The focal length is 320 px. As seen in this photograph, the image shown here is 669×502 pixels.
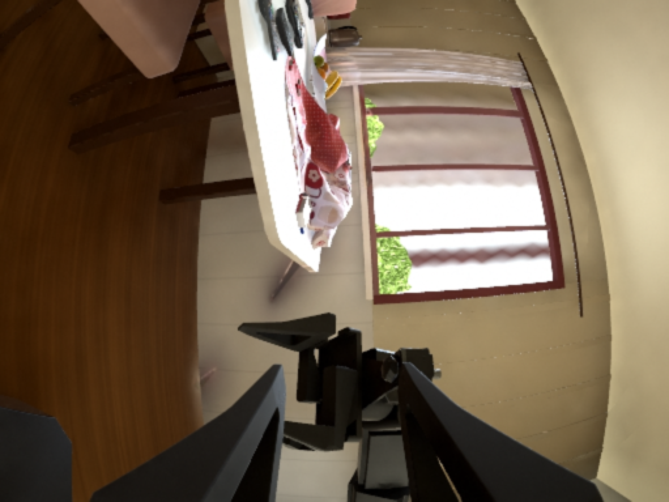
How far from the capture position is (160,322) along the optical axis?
1.323 metres

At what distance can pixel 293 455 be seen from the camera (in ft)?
4.920

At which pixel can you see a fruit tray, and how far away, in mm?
(315, 76), 1156 mm

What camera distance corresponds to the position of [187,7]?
726mm

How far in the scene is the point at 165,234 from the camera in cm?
142.0

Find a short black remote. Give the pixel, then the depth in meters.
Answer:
(288, 43), 0.712 meters

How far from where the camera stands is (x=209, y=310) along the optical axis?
1688mm

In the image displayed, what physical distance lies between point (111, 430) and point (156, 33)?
1.325 meters

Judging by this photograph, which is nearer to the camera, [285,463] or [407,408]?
[407,408]

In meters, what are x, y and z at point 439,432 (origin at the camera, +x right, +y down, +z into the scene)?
(0.024, 0.040, 0.061)

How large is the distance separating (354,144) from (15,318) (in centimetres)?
178.0

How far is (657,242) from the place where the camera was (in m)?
1.046

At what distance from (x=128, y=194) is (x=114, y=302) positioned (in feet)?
1.486

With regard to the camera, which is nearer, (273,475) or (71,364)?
(273,475)

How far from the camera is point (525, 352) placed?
1.480m

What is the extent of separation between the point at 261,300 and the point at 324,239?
746mm

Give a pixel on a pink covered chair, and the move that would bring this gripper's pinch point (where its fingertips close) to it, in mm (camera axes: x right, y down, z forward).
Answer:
[158, 49], offset (-471, -582, 539)

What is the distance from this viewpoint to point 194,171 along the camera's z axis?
1718 mm

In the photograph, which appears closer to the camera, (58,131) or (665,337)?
(58,131)

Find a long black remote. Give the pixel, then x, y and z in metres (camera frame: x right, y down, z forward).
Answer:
(268, 9), at (-0.134, -0.489, 0.510)

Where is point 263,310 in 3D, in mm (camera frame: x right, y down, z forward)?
(-381, 318, 1660)
